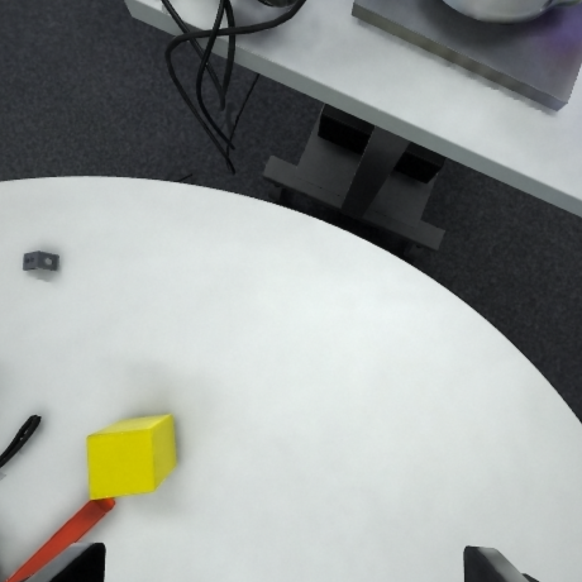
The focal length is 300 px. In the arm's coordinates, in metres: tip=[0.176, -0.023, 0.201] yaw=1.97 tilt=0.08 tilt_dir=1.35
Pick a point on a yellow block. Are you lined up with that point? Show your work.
Yellow block: at (114, 466)
Where the gripper would land: (286, 398)
Gap right in the picture ≈ -0.134 m
Gap up in the picture ≈ -0.041 m
Picture right, in the arm's axes = (cos(yaw), sin(yaw)) = (cos(1.97), sin(1.97)) = (-0.389, 0.921)
Picture up, in the arm's axes = (-sin(yaw), cos(yaw)) = (-0.921, -0.389)
Move = gap right × picture right + gap up × picture up = -0.134 × (-0.389, 0.921) + (-0.041) × (-0.921, -0.389) = (0.090, -0.107) m
New position = tip + move = (0.176, -0.023) + (0.090, -0.107) = (0.266, -0.130) m
Distance to move = √(0.090² + (-0.107)²) = 0.140 m
Lined up (within 0.02 m)? 0.140 ≥ 0.02, so no
